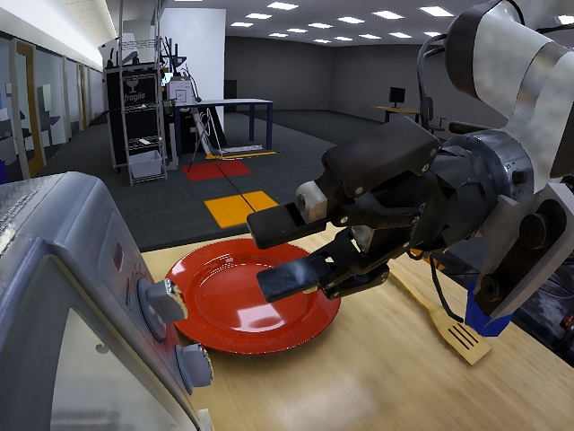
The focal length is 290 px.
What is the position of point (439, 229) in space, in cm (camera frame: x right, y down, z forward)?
(10.5, 1.0, 18.4)

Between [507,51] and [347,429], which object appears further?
[347,429]

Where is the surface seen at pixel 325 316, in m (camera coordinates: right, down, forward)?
(0.049, 0.129, 0.358)

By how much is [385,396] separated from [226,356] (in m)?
0.188

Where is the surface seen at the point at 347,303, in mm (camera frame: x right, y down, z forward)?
(89, 129, 413)

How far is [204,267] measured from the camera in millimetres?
452

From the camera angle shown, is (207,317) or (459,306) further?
(459,306)

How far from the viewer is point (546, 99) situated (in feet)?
0.500

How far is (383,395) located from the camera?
26.9 centimetres

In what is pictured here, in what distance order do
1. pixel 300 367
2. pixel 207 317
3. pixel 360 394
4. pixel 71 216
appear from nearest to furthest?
pixel 71 216, pixel 360 394, pixel 300 367, pixel 207 317

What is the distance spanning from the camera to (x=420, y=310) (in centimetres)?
39.8

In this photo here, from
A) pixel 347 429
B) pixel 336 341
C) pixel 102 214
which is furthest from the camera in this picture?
pixel 336 341

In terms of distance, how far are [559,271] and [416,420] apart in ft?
2.316

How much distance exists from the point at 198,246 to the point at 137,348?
43.4 cm

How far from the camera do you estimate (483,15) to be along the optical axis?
19.0 centimetres

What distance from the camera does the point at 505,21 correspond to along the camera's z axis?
175 mm

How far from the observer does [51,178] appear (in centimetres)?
11.8

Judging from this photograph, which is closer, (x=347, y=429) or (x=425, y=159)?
(x=425, y=159)

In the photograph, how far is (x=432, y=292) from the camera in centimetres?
43.7

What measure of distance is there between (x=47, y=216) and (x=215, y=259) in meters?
0.395

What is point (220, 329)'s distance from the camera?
34.8 centimetres

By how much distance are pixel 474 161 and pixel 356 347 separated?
0.262 m

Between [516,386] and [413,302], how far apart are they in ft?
0.688
